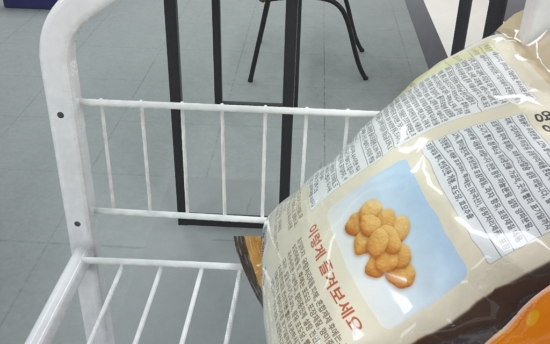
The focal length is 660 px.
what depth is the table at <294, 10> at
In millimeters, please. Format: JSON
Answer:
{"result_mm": 1621}
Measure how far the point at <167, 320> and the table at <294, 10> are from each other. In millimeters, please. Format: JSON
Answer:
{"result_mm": 826}
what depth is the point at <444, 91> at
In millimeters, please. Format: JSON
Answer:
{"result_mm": 308}
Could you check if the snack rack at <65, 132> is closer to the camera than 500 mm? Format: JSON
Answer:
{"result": true}
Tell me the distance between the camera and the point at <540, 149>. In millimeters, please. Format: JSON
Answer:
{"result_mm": 253}
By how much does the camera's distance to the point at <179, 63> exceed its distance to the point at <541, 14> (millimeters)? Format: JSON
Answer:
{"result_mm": 1409}
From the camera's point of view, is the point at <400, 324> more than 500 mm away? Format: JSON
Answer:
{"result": false}
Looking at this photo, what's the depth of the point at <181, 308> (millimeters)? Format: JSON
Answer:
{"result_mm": 1679}
